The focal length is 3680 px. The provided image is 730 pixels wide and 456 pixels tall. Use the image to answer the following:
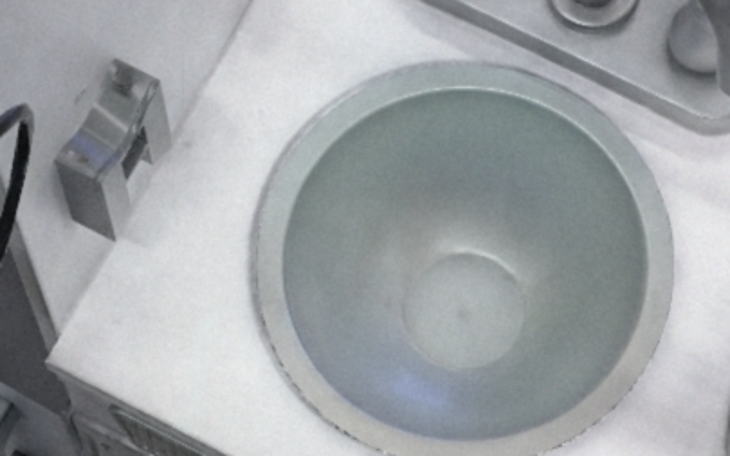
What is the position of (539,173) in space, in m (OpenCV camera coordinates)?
(0.071, -0.022, 1.497)

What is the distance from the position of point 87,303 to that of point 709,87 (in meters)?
0.260

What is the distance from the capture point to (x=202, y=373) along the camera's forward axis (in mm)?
1438

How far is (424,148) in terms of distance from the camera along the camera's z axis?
4.912 ft

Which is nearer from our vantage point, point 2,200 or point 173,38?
point 2,200

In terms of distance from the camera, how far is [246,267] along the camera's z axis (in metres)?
1.451

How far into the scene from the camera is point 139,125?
133.2 cm

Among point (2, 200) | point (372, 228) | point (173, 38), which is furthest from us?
point (372, 228)

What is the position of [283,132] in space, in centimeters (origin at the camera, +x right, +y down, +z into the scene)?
(-3.2, -3.8, 146.9)

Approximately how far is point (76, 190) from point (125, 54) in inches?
2.07

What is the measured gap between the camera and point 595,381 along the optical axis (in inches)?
57.17

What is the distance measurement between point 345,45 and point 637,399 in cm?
18.7

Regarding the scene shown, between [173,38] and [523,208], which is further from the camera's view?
[523,208]

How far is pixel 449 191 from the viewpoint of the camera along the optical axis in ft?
4.953

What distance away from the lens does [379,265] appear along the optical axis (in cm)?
150.7

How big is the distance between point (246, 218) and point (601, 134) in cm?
14.5

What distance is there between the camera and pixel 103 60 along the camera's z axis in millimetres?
1320

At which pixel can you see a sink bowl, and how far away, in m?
(433, 287), 1.510 m
